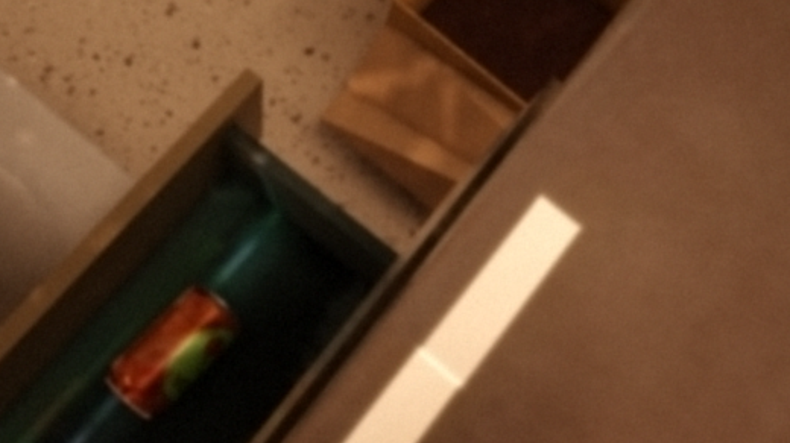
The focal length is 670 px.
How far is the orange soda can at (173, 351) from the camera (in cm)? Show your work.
True size ~ 12.2 cm
Endpoints: (124, 401), (224, 301)
Size in pixels = sqrt((224 - 124)**2 + (401 - 301)**2) = 141 px
Depth = focal length * true size / size in pixels = 670 * 12.2 / 141 = 58.0 cm
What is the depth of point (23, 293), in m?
0.645
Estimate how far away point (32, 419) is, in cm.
62.9
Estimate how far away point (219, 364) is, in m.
0.661
